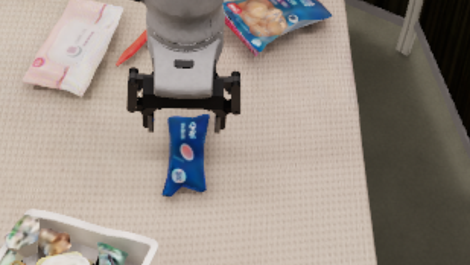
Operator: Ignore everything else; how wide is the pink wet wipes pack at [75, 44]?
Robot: Roughly 8.8 cm.
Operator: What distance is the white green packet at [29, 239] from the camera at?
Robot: Roughly 81.3 cm.
